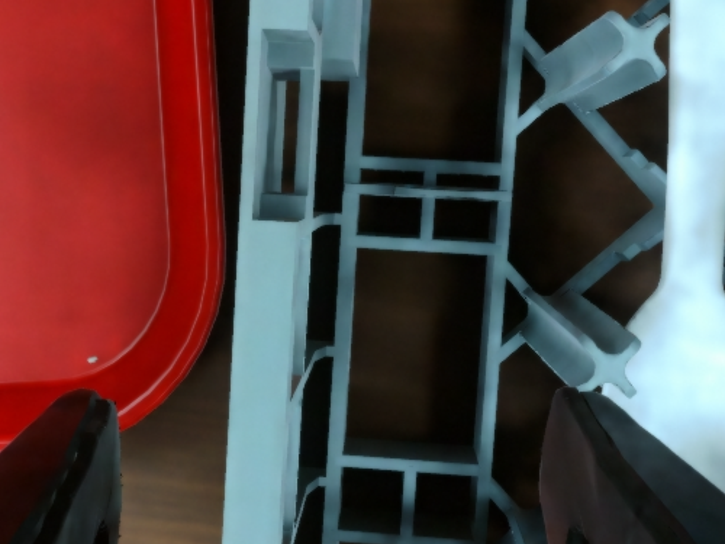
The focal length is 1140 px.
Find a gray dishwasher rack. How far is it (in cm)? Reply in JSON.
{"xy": [331, 22], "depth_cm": 21.6}
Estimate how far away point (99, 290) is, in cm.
28.6
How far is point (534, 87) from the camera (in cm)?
27.5
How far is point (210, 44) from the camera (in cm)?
26.1
